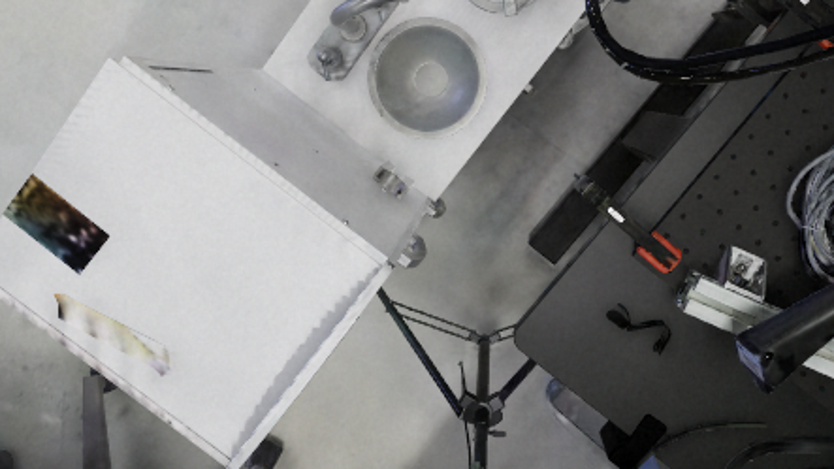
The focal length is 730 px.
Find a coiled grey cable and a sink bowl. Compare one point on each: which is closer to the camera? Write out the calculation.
Coiled grey cable: pixel (812, 232), depth ≈ 71.1 cm
Sink bowl: pixel (447, 63), depth ≈ 104.9 cm
Compare the depths: 71.1 < 104.9
Answer: coiled grey cable
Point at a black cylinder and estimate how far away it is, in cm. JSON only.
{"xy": [789, 334], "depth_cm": 66.3}
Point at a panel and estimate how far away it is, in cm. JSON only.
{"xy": [364, 298], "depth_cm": 62.4}
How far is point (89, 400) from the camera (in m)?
1.48
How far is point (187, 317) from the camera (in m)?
0.67
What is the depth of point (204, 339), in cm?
67.0
